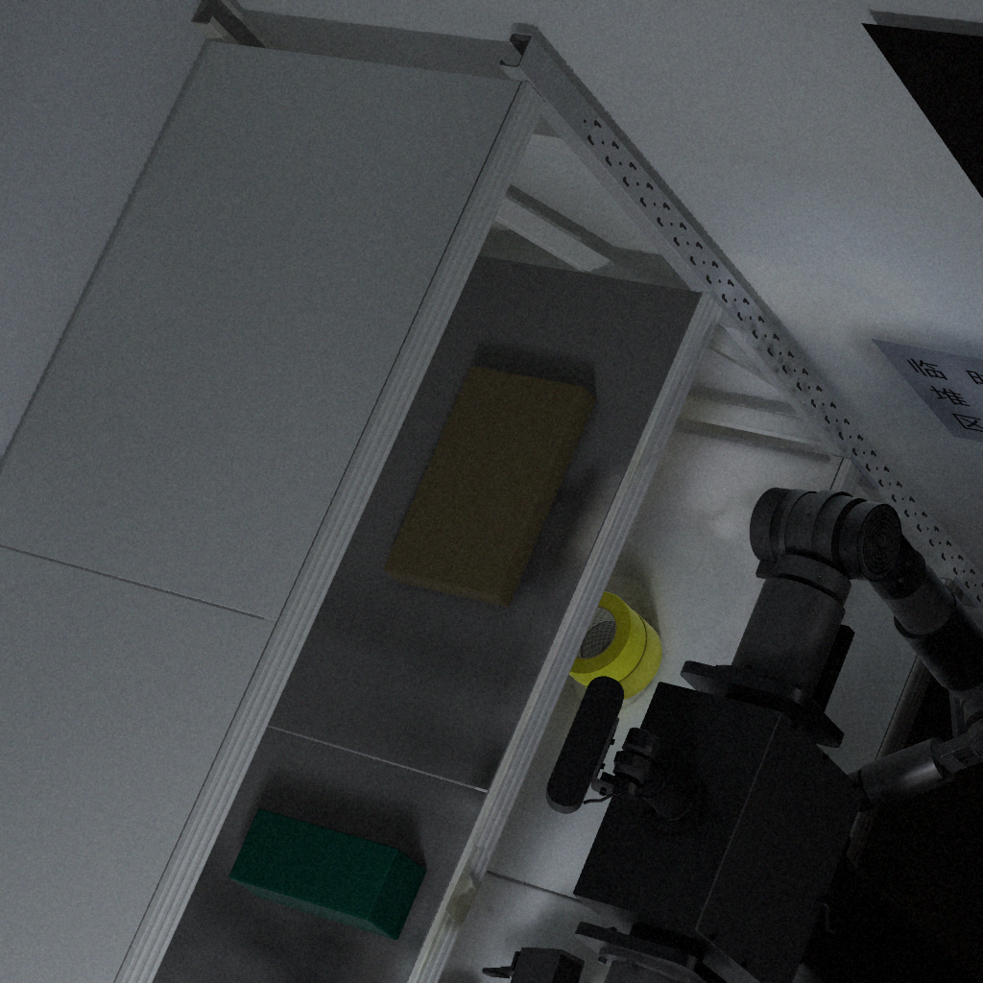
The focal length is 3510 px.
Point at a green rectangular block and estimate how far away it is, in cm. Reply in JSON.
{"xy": [381, 885], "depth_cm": 422.8}
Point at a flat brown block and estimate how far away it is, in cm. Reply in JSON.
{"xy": [498, 417], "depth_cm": 451.2}
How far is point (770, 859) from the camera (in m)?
4.025
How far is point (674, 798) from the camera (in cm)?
395.5
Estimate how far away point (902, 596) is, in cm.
416.9
